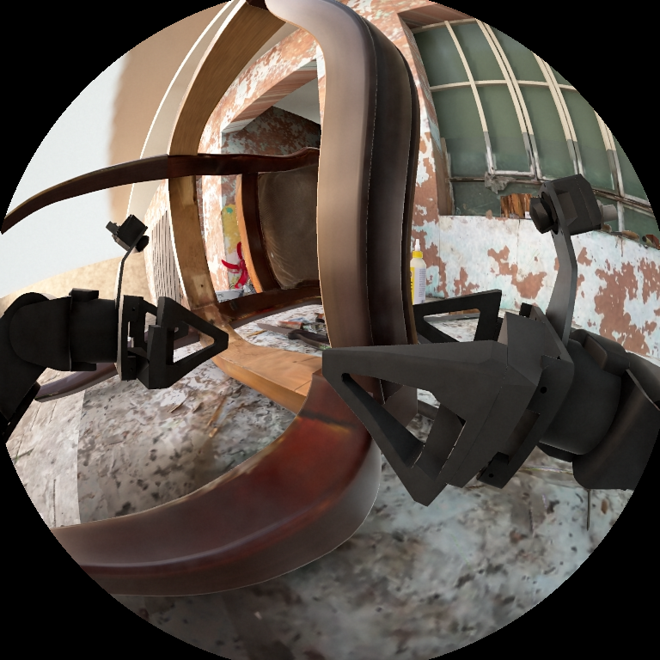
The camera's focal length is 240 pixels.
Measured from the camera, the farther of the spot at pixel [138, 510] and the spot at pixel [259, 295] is the spot at pixel [259, 295].
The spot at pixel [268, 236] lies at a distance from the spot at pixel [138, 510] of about 61.1 centimeters.
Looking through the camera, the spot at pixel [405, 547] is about 11.1 centimeters away.
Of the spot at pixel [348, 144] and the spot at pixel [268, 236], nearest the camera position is the spot at pixel [348, 144].
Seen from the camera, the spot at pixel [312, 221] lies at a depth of 64.6 centimeters.
